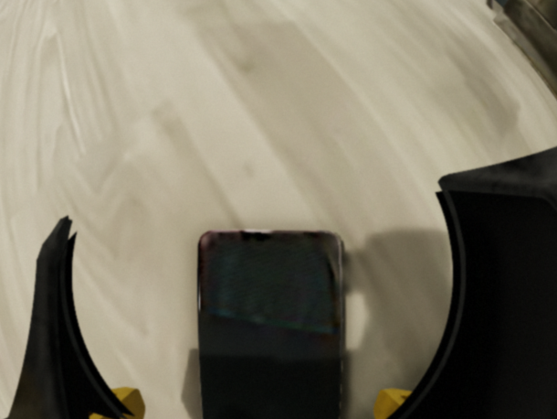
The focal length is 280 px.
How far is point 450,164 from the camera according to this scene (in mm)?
164

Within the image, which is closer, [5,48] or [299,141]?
[299,141]

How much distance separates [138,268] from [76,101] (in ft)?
0.474

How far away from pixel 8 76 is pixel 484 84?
48.2 centimetres

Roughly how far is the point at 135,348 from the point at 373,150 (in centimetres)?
18.2

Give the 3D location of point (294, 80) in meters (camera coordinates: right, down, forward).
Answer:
(0.011, -0.086, 0.172)

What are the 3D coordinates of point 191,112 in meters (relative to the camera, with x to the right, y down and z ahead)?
(-0.055, -0.062, 0.163)

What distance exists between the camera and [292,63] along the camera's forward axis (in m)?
0.176

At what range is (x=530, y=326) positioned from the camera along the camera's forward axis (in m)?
0.013

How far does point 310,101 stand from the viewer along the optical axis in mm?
168

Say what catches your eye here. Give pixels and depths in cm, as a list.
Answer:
- phone [272,306]: 12.8 cm

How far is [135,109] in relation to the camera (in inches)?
6.38

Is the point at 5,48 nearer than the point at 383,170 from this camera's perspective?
No

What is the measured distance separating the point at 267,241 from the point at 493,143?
19.5 centimetres

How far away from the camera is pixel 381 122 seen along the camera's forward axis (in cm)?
16.7

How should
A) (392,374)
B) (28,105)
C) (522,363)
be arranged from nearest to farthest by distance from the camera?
(522,363) → (392,374) → (28,105)

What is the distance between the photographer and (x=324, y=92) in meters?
0.170

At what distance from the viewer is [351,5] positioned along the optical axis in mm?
199
